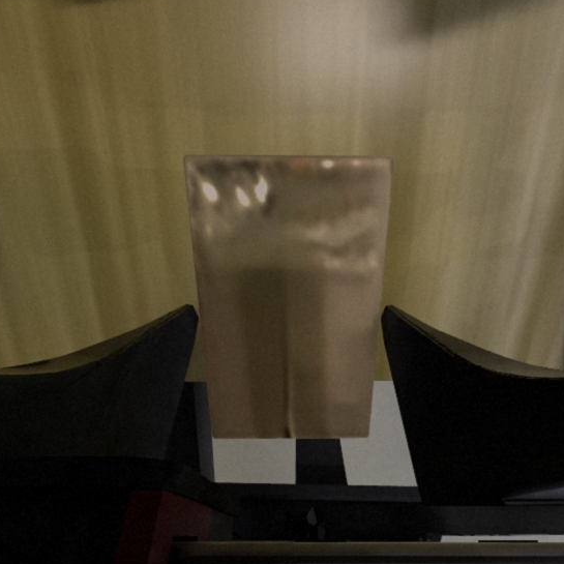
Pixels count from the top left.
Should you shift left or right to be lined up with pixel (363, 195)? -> right
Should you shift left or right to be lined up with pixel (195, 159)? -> left
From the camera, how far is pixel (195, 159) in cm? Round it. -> 13
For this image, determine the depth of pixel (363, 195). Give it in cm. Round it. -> 14
